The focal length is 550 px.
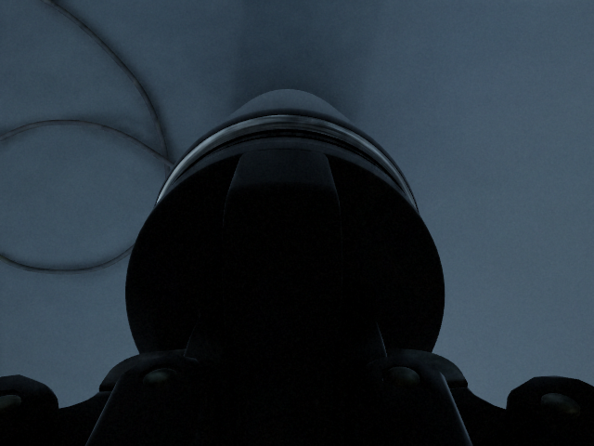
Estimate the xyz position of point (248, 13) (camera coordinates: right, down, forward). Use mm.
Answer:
(-32, -138, 361)

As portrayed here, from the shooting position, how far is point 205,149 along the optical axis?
0.503 ft

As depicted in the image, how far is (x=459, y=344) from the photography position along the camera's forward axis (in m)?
0.412

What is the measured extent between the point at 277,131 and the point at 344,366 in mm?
77

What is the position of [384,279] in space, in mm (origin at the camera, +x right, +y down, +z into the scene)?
(19, 12, 118)

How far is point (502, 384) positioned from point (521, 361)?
0.074 ft

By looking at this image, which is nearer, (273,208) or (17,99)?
(273,208)

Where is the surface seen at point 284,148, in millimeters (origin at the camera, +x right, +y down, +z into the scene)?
(-3, -16, 120)

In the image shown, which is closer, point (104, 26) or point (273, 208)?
point (273, 208)

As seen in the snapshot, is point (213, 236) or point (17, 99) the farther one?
point (17, 99)

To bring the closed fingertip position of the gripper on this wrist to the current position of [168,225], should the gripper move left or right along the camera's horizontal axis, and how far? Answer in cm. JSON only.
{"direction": "left", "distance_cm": 2.6}

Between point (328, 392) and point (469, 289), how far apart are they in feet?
1.095

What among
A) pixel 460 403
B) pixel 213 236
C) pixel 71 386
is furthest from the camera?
pixel 71 386

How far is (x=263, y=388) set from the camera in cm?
9.1

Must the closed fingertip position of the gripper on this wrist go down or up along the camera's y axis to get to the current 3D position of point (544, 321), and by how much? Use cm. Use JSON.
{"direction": "down", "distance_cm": 5.2}

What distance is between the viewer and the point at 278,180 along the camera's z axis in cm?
9.5

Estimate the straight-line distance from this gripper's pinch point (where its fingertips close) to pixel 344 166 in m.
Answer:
0.036

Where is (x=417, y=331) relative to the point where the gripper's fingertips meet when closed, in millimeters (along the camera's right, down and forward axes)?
(29, 3, 3)

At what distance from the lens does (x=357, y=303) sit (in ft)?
0.338

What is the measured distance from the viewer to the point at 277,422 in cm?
9.3

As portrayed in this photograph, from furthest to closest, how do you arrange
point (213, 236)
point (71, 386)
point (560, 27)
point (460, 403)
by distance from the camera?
1. point (71, 386)
2. point (560, 27)
3. point (213, 236)
4. point (460, 403)

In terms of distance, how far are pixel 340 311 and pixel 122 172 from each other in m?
0.329

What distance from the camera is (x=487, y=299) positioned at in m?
0.404

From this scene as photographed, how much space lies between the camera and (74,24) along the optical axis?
364mm

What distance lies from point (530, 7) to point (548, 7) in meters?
0.011

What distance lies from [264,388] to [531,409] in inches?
1.67

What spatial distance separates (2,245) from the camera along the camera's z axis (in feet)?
1.310
